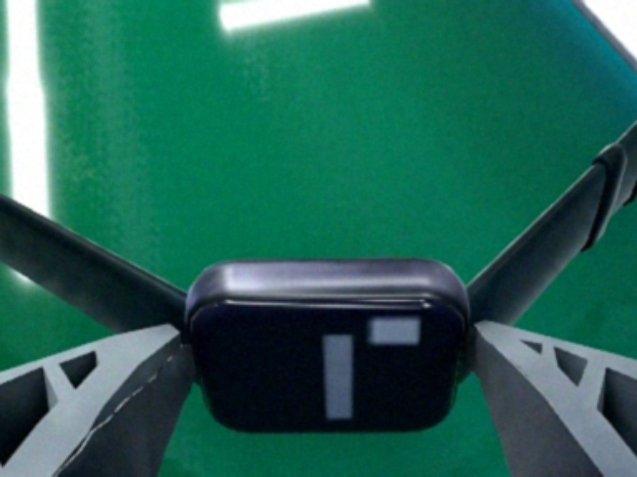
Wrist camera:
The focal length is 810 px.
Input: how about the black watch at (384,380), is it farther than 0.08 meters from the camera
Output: yes
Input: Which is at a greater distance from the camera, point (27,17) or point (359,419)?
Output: point (27,17)
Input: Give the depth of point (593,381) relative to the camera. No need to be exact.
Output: ~0.09 meters
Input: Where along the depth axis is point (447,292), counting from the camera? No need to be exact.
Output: ~0.11 meters
